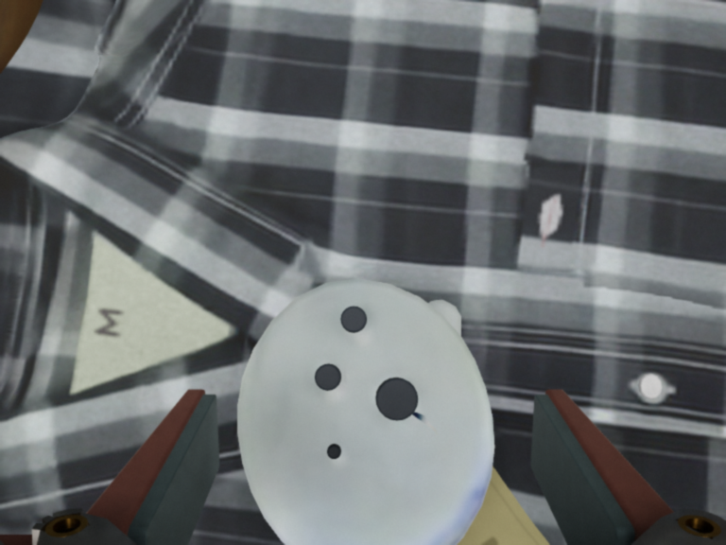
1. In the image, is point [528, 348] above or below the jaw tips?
Above.
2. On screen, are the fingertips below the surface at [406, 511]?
No.
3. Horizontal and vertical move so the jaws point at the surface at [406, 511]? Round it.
0.01 m right, 0.03 m down.
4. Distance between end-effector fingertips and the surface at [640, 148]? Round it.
0.15 m.
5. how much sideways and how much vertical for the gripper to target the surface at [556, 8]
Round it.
0.07 m right, 0.11 m up.
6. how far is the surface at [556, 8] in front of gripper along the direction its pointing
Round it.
0.11 m.
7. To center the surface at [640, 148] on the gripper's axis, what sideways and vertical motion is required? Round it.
0.10 m right, 0.06 m up.
